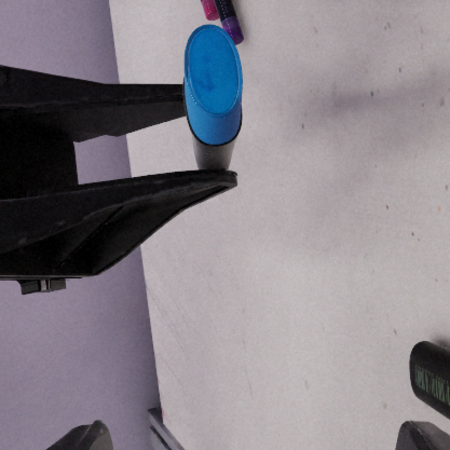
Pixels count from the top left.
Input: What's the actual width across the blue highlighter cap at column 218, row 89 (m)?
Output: 0.016 m
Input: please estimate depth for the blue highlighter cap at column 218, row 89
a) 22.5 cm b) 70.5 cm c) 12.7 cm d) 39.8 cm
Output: a
